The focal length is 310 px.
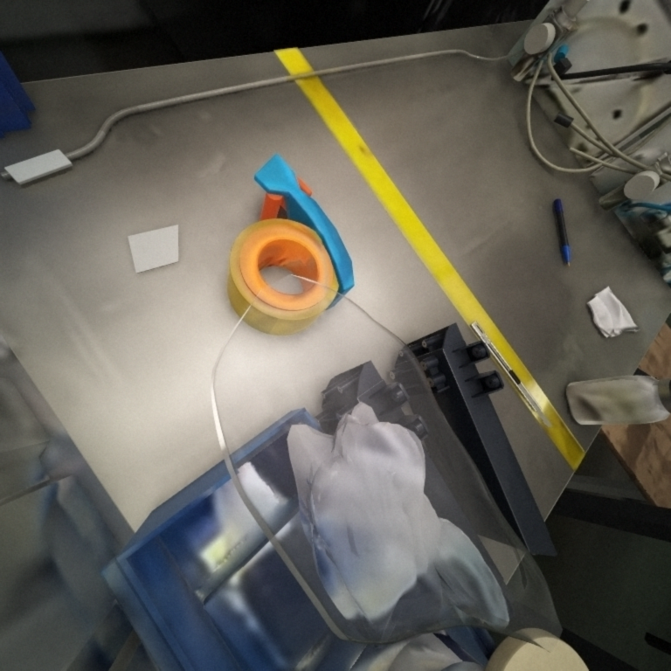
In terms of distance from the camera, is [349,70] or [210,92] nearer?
[210,92]

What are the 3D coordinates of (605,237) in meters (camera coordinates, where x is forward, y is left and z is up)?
(0.602, -0.521, 0.190)

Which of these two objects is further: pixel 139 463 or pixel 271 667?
pixel 139 463

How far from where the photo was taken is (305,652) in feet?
0.696

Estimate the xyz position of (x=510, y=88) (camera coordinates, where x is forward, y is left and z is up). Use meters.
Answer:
(0.629, -0.353, 0.497)

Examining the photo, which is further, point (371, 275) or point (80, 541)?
point (371, 275)

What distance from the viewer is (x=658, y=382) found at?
1.193ft

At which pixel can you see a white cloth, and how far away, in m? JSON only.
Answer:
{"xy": [607, 318], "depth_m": 0.512}

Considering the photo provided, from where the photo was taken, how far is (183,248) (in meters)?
0.307

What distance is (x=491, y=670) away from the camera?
0.634 ft

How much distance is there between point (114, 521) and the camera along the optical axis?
0.234 metres

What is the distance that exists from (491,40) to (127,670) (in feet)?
3.418

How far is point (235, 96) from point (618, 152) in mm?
648

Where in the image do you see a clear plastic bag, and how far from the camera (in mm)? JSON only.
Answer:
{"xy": [336, 501], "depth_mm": 130}

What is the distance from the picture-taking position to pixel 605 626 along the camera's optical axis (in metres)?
1.162

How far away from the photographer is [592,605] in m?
1.168

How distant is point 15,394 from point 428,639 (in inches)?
13.49

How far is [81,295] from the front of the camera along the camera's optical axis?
266 mm

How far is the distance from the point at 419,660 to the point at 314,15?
44.24 inches
